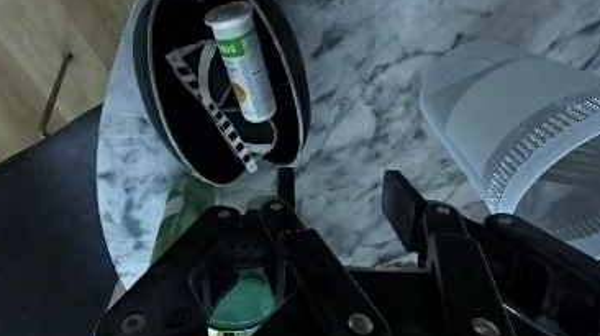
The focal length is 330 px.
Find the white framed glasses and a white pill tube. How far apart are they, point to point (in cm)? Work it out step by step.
White framed glasses: pixel (207, 51), depth ≈ 23.6 cm
White pill tube: pixel (236, 61), depth ≈ 22.9 cm
Gap across the image ≈ 2.3 cm
Depth gap = 23.6 − 22.9 = 0.7 cm
Total distance = √(gap across the image² + depth gap²) = √(2.3² + 0.7²) = 2.4 cm
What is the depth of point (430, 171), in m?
0.34
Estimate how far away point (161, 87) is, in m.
0.24
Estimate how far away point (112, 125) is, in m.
0.29
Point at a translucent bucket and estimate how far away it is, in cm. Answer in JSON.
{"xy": [590, 182], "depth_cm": 23.0}
